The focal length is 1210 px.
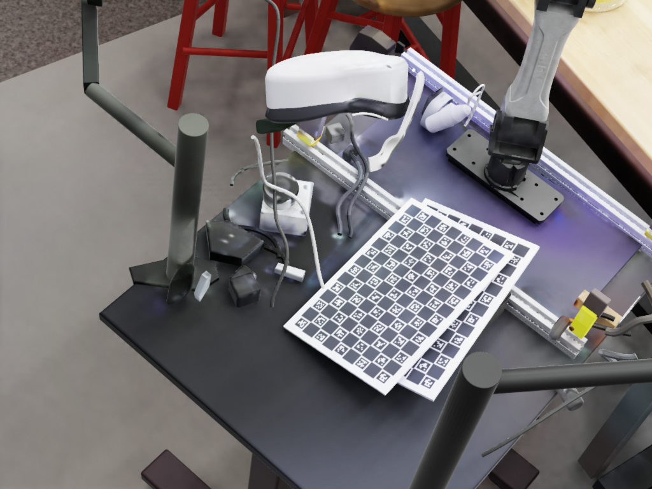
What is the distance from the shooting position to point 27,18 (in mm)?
3160

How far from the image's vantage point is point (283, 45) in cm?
319.1

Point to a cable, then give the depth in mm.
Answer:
(339, 211), 1920 mm

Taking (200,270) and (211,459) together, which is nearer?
(200,270)

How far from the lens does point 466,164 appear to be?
6.484 feet

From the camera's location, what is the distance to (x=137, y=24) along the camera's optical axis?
125.39 inches

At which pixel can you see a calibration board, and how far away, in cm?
(460, 262), 181.8 cm

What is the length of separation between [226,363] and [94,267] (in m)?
1.092

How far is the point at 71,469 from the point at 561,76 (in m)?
1.281

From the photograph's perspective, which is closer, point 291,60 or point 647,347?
point 291,60

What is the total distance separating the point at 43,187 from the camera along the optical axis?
2882 mm

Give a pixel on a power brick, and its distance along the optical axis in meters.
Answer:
(242, 248), 1.848 meters

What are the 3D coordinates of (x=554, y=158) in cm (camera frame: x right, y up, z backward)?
(37.9, 14.3, -200.3)

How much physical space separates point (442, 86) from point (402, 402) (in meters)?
0.594

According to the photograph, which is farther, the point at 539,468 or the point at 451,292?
the point at 539,468

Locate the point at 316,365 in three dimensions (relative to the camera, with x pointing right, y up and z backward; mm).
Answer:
(-14, -178, -1780)

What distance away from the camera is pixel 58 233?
2.818m

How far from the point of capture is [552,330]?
1794 mm

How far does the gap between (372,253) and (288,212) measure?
0.144m

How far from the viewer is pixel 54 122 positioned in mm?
2986
